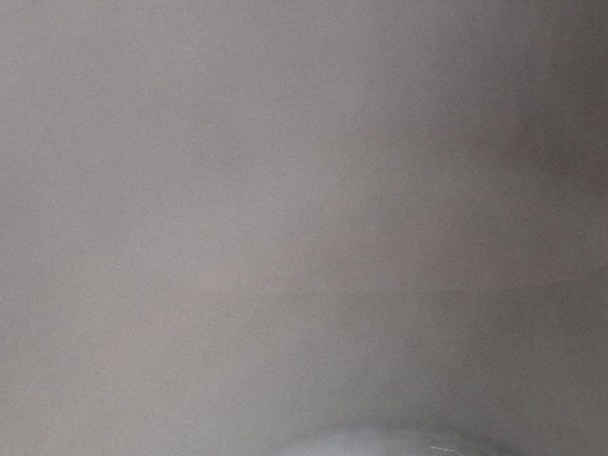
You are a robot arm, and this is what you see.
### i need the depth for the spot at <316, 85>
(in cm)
10.7cm

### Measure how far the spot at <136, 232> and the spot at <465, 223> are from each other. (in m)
0.035m

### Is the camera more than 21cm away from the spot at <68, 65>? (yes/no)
No

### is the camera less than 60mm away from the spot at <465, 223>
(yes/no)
No

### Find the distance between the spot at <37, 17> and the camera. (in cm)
8.9cm

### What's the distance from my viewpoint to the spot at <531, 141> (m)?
0.108m

